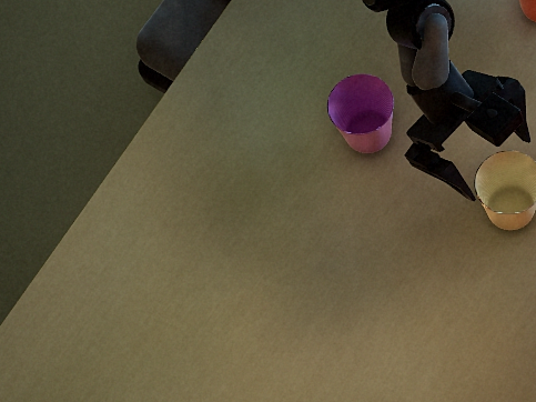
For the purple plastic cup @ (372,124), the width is 0.08 m.
